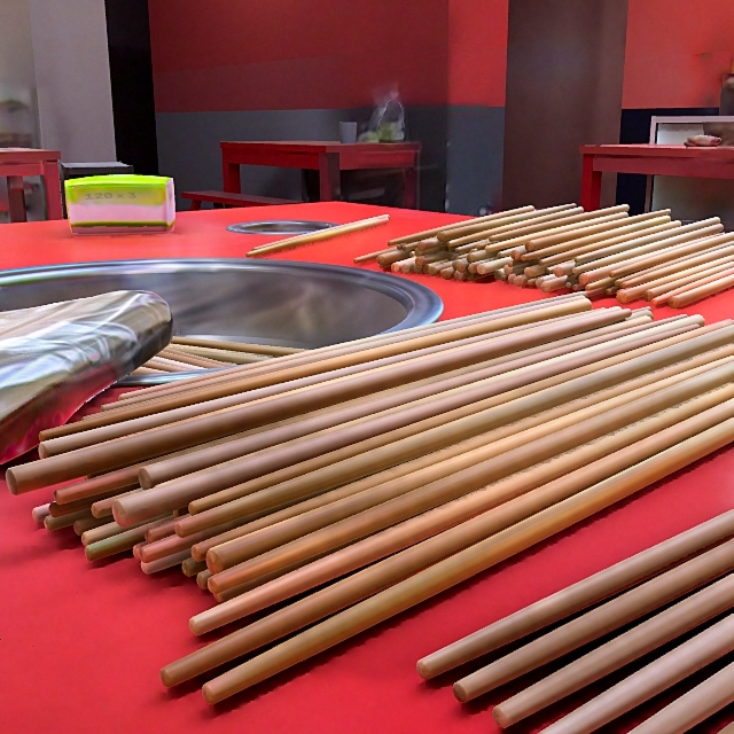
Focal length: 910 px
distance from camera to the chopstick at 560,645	190 mm
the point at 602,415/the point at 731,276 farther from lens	the point at 731,276
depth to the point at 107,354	377 mm
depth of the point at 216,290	735 mm
